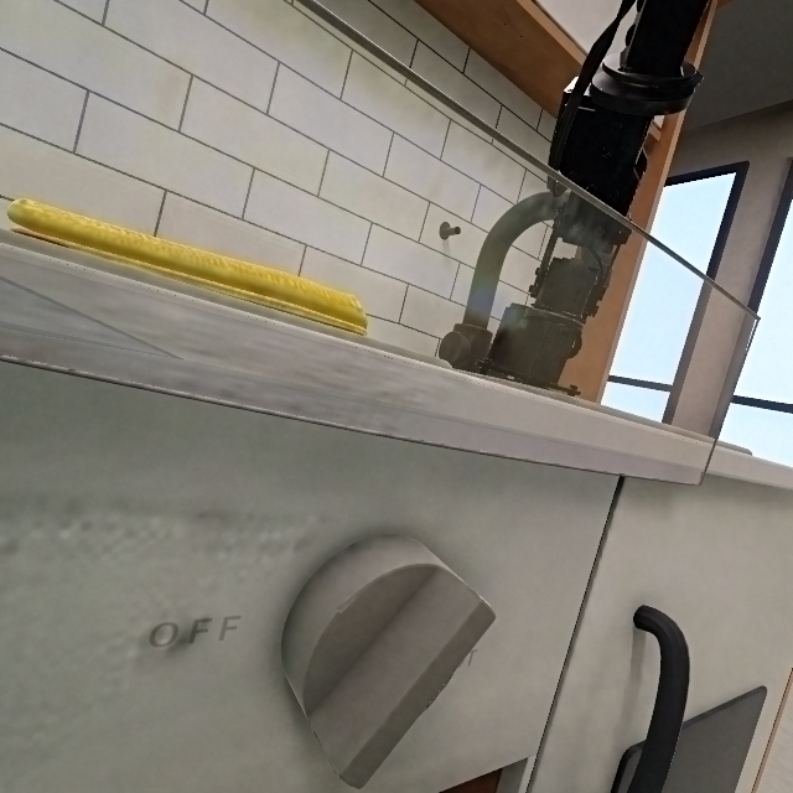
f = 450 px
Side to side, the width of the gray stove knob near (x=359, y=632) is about 3.2 cm.
